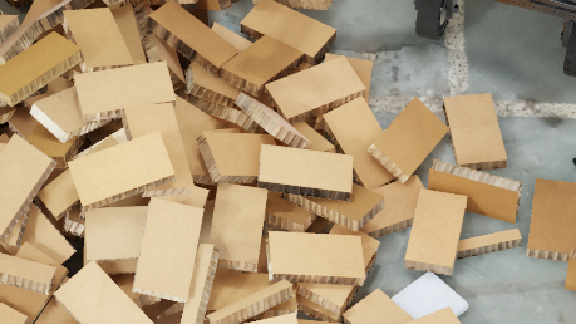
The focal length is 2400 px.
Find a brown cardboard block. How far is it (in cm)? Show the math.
Position in the image: (431, 253)
Edges: (411, 227), (460, 237)
Apparent size = sqrt((460 - 411)^2 + (237 - 227)^2) = 50 px
Actual size: about 9.6 cm
Depth = focal length * actual size / apparent size = 2400 * 9.6 / 50 = 460.8 cm
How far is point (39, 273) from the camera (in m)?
4.416
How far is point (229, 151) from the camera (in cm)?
458.1
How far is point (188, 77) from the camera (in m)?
4.800
